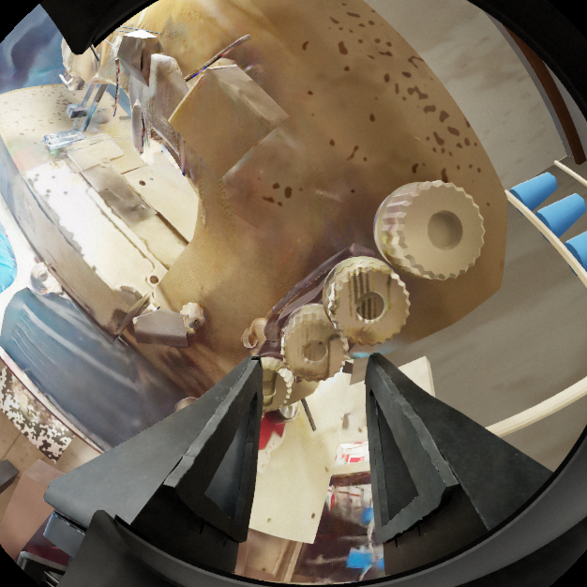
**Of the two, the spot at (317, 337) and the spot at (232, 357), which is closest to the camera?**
the spot at (317, 337)

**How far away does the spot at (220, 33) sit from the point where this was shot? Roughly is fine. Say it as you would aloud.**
eight centimetres

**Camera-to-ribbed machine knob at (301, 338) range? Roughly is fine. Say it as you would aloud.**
ten centimetres

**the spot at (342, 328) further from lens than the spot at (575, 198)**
no

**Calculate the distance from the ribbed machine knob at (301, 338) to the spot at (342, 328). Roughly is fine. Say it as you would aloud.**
two centimetres

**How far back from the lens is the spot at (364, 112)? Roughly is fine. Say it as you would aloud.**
nine centimetres

